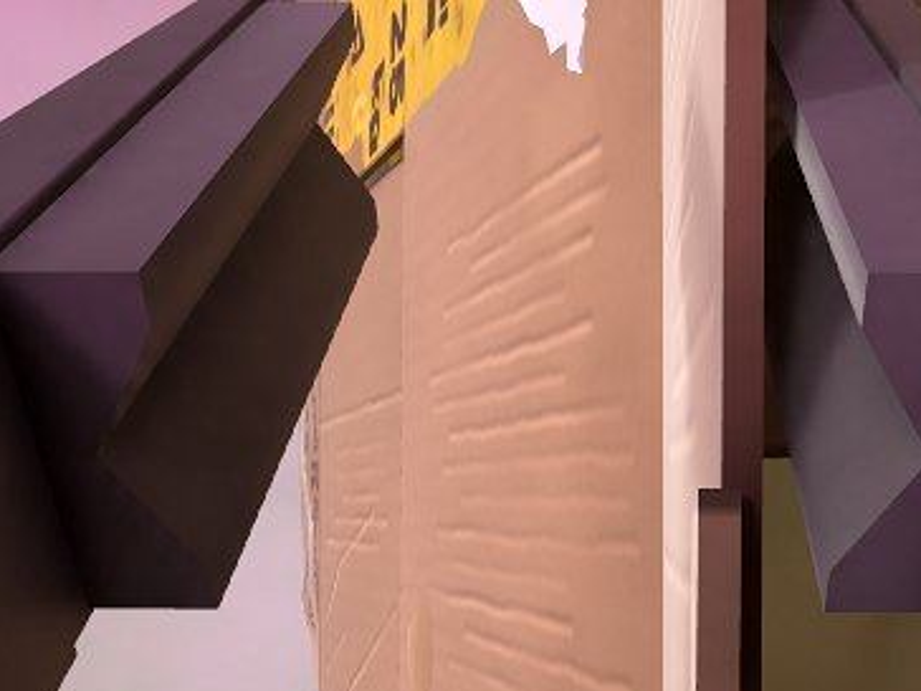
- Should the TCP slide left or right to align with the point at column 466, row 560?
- left
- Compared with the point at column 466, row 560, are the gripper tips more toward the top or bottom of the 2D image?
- top
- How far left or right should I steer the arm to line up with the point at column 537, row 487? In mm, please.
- 9 mm to the left
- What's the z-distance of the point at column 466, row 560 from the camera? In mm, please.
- ~263 mm
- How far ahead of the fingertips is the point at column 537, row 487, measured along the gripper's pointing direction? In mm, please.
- ~76 mm
